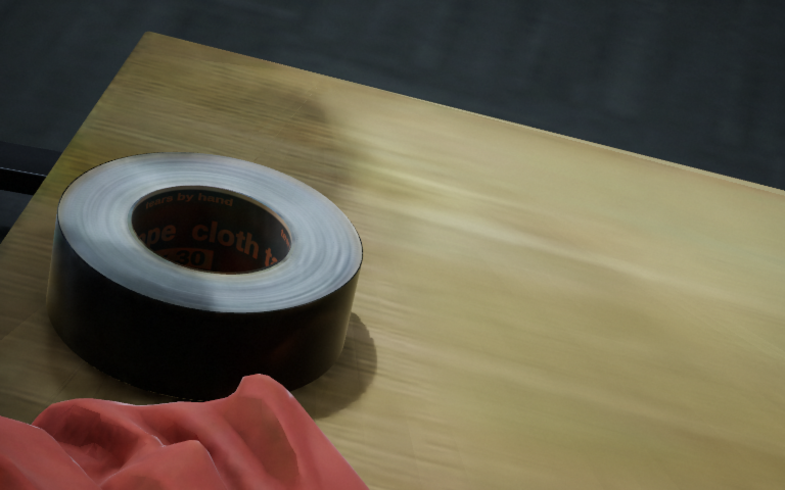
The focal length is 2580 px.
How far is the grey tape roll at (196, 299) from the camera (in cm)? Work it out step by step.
Physical size ≈ 14.2 cm
Edge pixels: (51, 255), (353, 298)
Size in pixels = √((353 − 51)² + (298 − 255)²) = 305 px
Depth = focal length × physical size / size in pixels = 2580 × 14.2 / 305 = 120.1 cm
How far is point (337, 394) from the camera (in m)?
1.209
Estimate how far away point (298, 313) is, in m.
1.175
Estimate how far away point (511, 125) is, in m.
1.475
